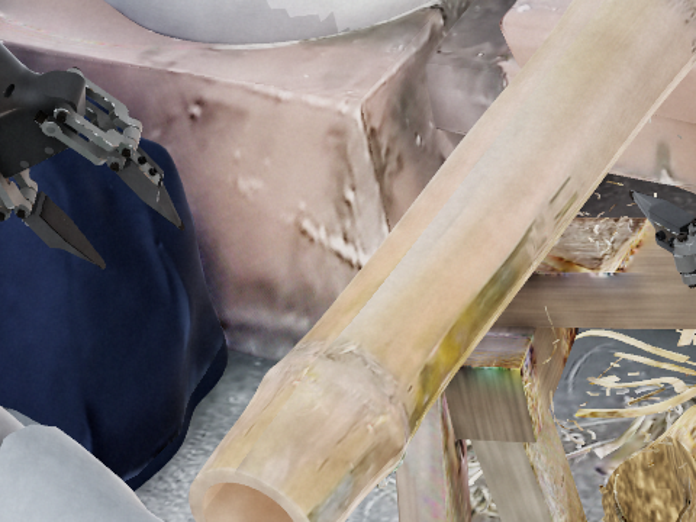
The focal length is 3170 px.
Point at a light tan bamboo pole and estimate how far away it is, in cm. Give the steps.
Pixel: (367, 369)
Opposite edges: (396, 224), (507, 305)
Size in pixels = √((507 − 396)² + (305 − 224)²) = 137 px
Real size ≈ 7.7 cm
Depth = focal length × real size / size in pixels = 3170 × 7.7 / 137 = 178.2 cm
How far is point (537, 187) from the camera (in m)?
1.809
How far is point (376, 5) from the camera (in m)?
2.388
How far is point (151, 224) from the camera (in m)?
2.399
